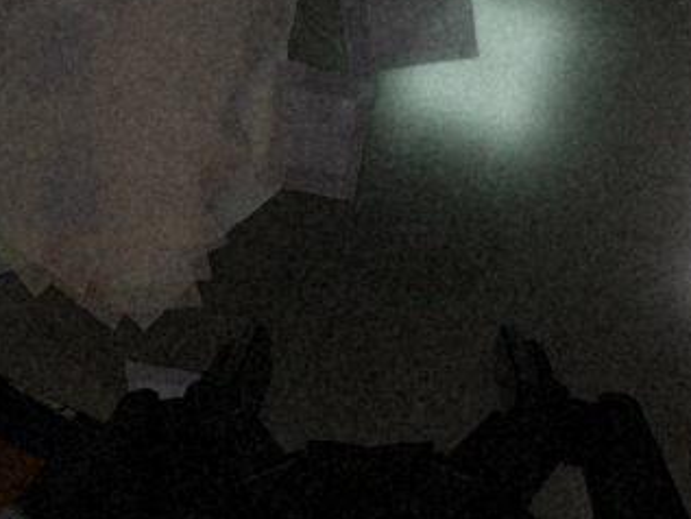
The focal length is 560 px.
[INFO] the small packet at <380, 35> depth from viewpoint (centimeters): 26.6
